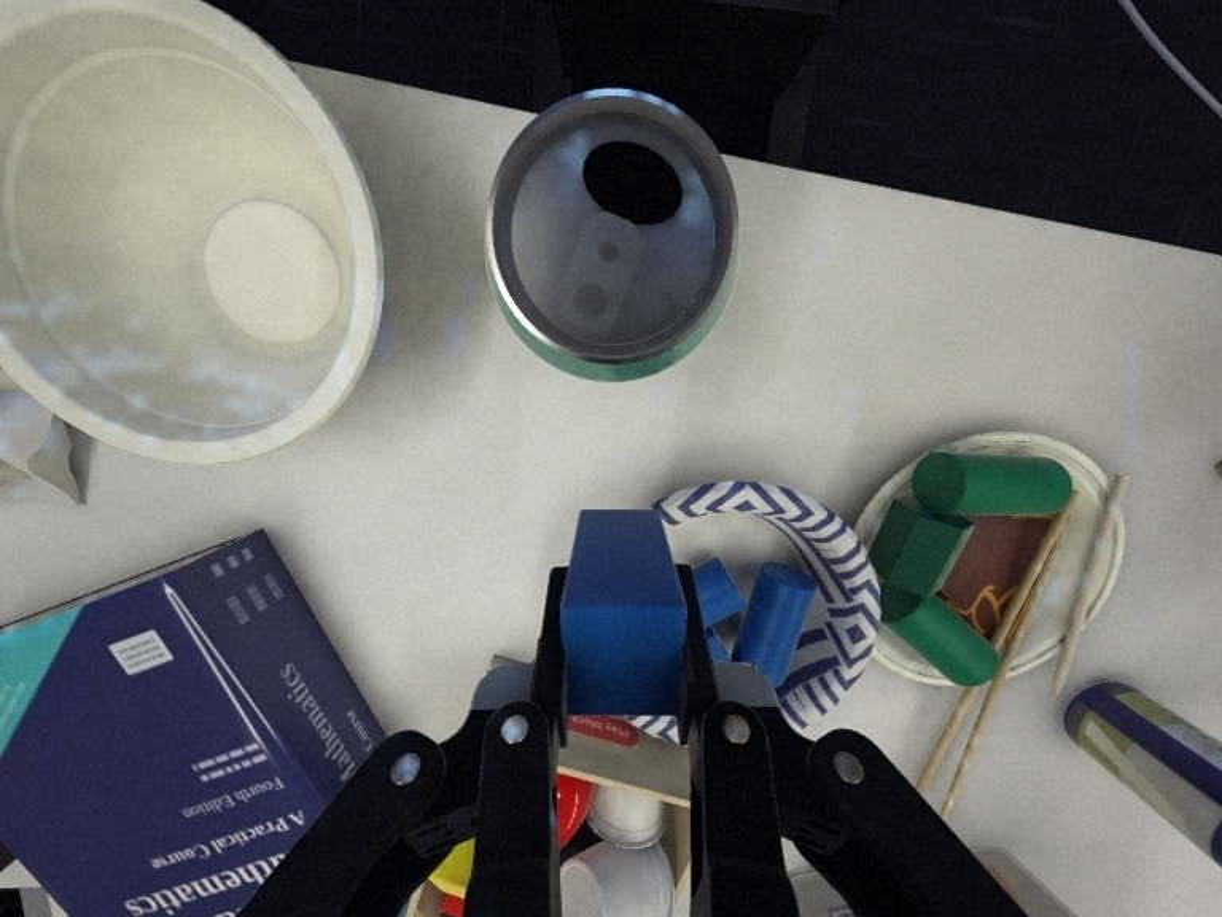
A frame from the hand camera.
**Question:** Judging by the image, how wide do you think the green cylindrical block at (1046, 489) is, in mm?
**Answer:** 28 millimeters

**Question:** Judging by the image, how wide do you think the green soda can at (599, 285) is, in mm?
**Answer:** 56 millimeters

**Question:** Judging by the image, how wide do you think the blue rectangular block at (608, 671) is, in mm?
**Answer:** 28 millimeters

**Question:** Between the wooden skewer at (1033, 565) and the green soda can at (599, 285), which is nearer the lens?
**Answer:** The green soda can

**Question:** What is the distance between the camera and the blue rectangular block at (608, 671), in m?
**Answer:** 0.100 meters

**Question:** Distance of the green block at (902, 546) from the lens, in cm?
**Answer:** 21.0 centimeters

